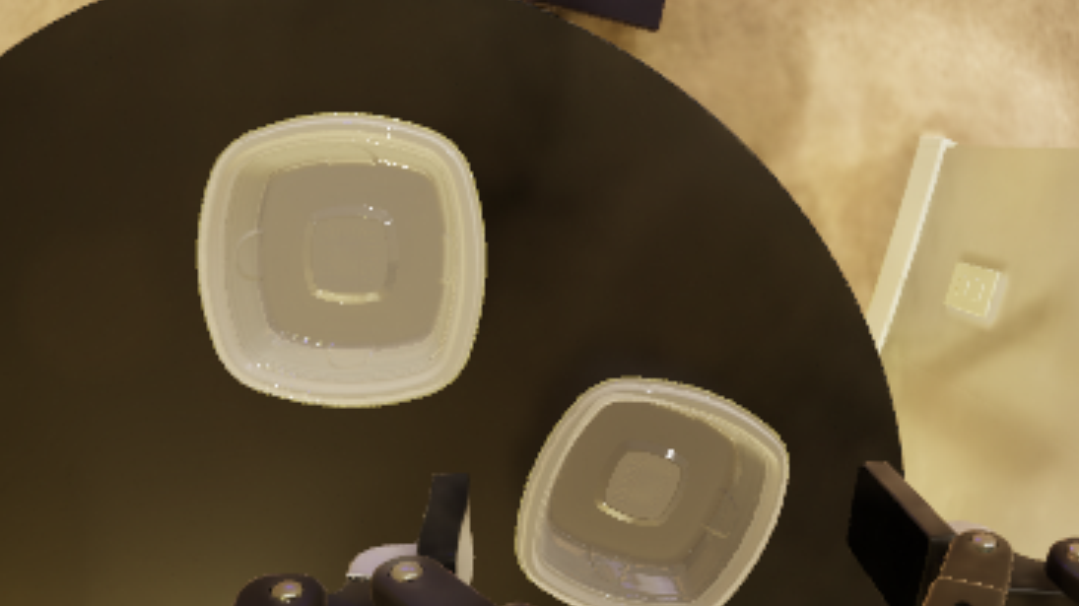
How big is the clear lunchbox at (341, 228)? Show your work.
Physical size ~ 17.3 cm
Opposite edges: (341, 116), (341, 407)
Size in the image = 407 - 116 = 291 px
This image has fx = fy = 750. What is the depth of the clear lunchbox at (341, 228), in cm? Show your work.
Depth = focal length * physical size / size in the image = 750 * 17.3 / 291 = 44.6 cm
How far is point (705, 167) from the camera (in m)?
0.481
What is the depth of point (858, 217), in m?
1.249
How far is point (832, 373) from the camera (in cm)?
52.8
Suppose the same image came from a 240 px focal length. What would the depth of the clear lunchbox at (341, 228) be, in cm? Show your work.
Depth = focal length * physical size / size in the image = 240 * 17.3 / 291 = 14.3 cm
